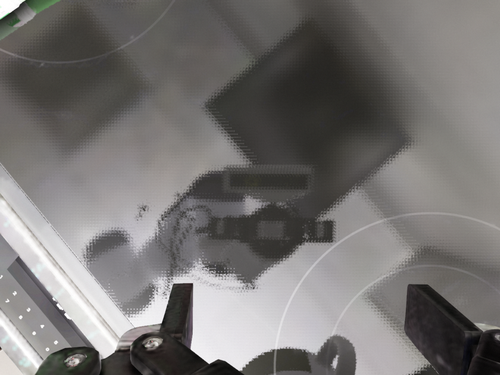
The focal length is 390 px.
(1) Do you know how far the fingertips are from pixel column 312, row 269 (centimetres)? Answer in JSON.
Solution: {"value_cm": 12.7}
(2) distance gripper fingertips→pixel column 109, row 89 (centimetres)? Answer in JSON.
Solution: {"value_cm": 21.0}
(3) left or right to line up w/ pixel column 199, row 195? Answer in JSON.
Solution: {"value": "left"}
